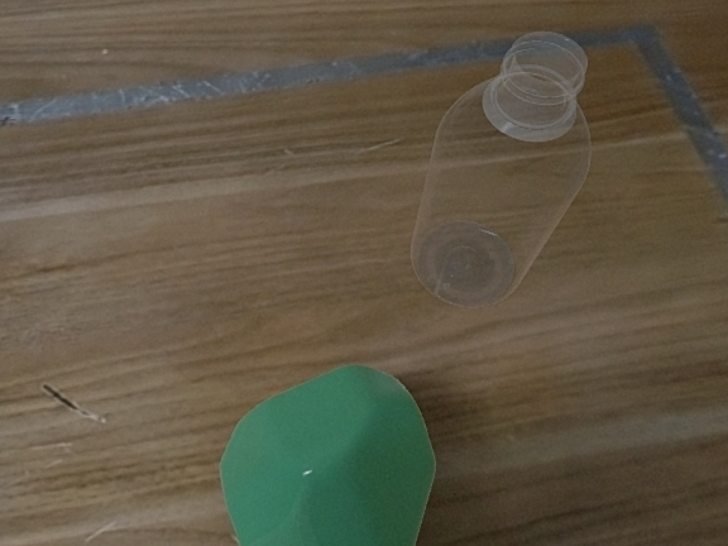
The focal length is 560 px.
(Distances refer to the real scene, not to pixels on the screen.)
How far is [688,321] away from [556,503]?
0.120 metres

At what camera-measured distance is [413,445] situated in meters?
0.198

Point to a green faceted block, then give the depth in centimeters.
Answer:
(331, 439), 17.4 centimeters

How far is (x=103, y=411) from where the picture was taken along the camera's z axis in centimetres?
26.3

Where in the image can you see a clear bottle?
(506,196)

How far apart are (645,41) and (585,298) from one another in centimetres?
21.0

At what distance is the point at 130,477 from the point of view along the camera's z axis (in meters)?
0.250

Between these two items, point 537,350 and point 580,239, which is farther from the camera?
point 580,239

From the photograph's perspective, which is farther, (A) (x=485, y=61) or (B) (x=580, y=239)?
(A) (x=485, y=61)

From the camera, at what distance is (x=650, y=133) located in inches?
13.96

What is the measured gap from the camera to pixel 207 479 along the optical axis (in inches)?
9.87

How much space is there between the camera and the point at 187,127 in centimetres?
34.5

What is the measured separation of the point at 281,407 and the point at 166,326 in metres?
0.113

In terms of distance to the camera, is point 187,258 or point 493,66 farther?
point 493,66

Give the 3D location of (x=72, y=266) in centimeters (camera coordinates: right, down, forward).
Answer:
(-15.8, -0.4, 29.7)

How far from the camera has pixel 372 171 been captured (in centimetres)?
33.4

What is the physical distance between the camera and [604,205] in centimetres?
32.8

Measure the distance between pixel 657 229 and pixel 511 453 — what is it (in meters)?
0.156

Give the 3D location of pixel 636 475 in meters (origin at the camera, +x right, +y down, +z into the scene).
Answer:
(0.123, 0.092, 0.260)
